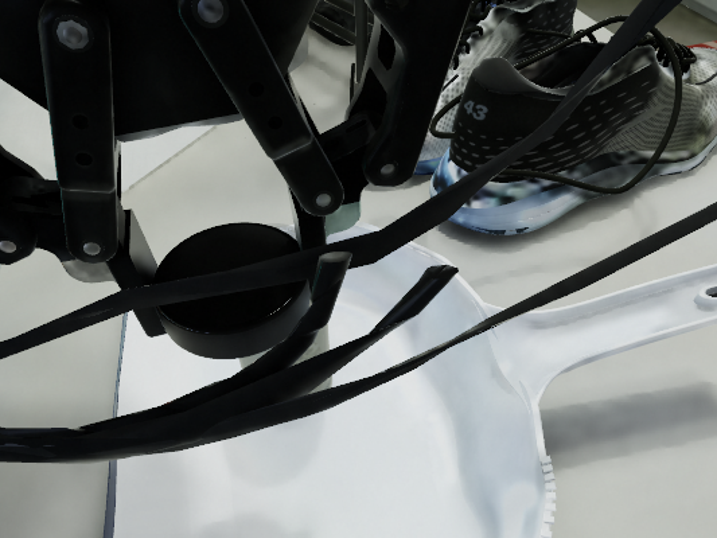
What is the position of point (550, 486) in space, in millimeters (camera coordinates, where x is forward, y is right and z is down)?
(213, 73, 83)

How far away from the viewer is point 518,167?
0.36 metres

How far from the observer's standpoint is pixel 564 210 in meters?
0.39

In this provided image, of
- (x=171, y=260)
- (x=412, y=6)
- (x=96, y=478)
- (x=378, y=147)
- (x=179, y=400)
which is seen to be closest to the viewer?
(x=179, y=400)

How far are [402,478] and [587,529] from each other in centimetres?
8.5

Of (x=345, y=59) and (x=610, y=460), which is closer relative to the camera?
(x=610, y=460)

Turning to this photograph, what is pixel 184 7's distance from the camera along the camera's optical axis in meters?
0.10

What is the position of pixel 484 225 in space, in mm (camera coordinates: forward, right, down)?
(376, 85, -30)

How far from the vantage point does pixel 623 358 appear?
32.0cm

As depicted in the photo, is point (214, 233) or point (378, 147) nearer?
point (378, 147)

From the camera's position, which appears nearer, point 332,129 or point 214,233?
point 332,129

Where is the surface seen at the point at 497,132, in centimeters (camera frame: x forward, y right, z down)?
(33.8, 8.4, -8.3)

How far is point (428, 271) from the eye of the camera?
7.1cm

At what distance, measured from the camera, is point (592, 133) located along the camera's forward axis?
1.192 feet

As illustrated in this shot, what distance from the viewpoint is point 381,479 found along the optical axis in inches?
10.58

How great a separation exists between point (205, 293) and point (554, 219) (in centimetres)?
35.6

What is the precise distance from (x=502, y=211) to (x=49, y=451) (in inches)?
13.06

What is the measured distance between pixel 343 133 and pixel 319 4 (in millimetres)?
532

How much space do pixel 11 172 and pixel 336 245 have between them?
0.11 m

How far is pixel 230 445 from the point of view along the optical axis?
280mm

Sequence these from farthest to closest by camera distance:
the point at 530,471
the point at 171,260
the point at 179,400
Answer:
the point at 530,471 > the point at 171,260 > the point at 179,400

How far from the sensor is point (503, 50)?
43.6 centimetres

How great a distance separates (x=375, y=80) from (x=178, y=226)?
0.940ft
